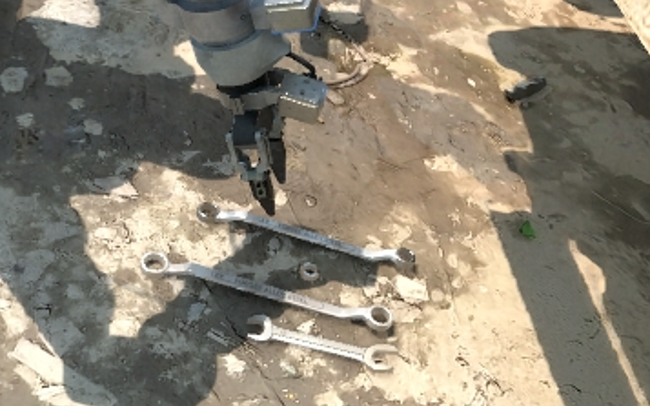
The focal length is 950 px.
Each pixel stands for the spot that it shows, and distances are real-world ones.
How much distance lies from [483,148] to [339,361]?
0.459 meters

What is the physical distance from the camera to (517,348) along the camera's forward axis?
109.0 cm

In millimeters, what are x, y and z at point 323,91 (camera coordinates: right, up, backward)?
(-1, 110, -976)

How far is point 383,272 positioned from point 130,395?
0.344 metres

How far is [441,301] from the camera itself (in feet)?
3.686

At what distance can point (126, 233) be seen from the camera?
111.2cm

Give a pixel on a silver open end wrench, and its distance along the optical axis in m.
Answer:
(337, 348), 1.034 m

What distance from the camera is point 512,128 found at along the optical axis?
1.402 metres

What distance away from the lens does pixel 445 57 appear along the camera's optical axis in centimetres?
150.4

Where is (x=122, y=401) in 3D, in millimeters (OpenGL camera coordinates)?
(-201, -198, -946)

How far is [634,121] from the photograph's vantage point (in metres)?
1.476

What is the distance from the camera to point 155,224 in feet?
3.711

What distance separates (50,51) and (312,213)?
436 millimetres

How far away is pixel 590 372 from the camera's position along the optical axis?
42.66 inches
